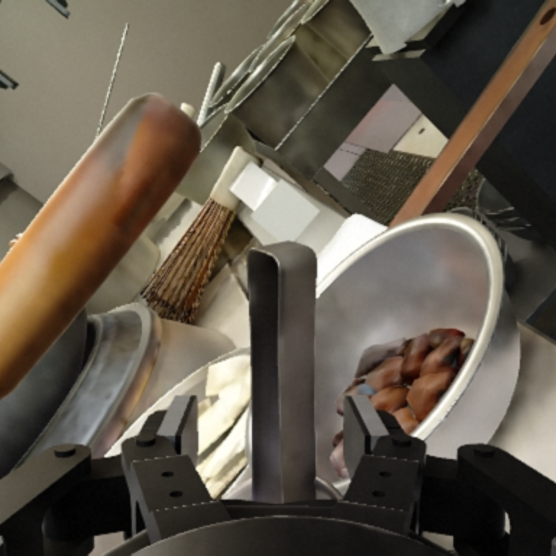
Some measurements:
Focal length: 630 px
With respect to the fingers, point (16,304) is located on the left.
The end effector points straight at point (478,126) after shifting 140 mm to the right and 117 mm up.
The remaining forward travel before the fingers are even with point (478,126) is 236 mm.
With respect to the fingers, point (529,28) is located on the right.
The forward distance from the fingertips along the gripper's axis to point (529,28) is 254 mm.
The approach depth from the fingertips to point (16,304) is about 24 mm.
